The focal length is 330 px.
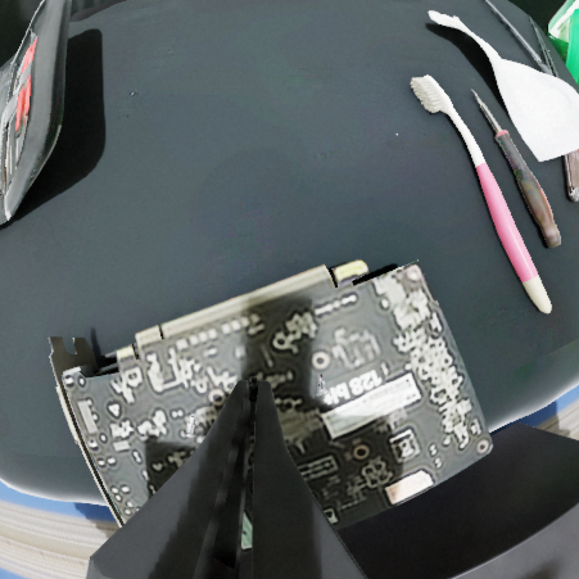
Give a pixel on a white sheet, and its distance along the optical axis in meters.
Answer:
[552,129], 0.173 meters

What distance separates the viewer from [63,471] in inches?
6.18

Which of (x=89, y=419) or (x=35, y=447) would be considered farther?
(x=35, y=447)

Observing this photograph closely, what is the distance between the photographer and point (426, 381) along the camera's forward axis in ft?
0.415

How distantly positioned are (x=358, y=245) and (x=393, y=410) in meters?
0.087

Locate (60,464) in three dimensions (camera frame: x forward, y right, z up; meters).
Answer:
(0.155, -0.140, -0.115)

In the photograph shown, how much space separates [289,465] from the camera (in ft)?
0.228

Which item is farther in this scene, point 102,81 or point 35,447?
point 102,81

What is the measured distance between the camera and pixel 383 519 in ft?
0.898

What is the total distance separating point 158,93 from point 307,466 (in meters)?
0.233

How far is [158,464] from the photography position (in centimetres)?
12.1

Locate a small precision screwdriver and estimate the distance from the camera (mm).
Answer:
(538, 209), 165 mm

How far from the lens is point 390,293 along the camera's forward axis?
13.1 centimetres

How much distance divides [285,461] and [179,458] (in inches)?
2.91

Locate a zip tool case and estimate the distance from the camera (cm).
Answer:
[36,150], 12.5 cm

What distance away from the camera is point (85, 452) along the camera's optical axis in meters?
0.117

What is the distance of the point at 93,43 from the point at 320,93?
0.209m

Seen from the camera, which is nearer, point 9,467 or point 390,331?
point 390,331

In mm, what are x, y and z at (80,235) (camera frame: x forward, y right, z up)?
(171, -127, 29)

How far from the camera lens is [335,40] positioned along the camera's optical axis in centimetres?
19.2
